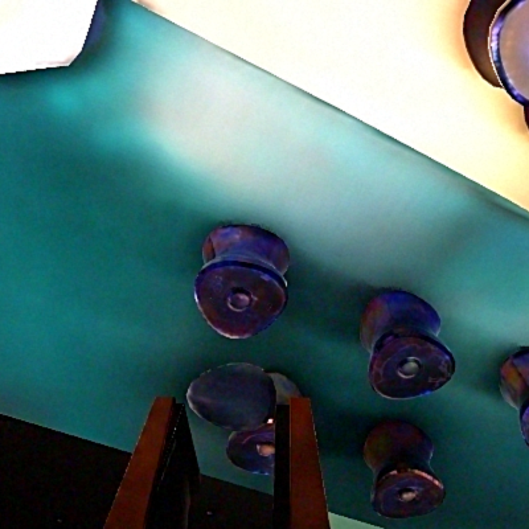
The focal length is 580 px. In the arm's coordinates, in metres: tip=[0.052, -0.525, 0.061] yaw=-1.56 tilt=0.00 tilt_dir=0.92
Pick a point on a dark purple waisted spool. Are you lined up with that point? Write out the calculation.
Dark purple waisted spool: at (397, 314)
Where the gripper would land: (247, 321)
Offset right in the image ≈ 0.042 m
Offset up in the image ≈ 0.009 m
Image right, in the arm's axes = (cos(yaw), sin(yaw)) = (cos(-1.56), sin(-1.56)) = (0.011, -1.000)
Image up, in the arm's axes = (-sin(yaw), cos(yaw)) = (1.000, 0.011)
Move = offset right × image right + offset up × image up = 0.042 × (0.011, -1.000) + 0.009 × (1.000, 0.011) = (0.009, -0.042) m
Target = tip + move = (0.052, -0.525) + (0.009, -0.042) = (0.061, -0.567) m
Length of the move = √(0.009² + (-0.042)²) = 0.043 m
Lined up (within 0.02 m)? 0.043 ≥ 0.02, so no
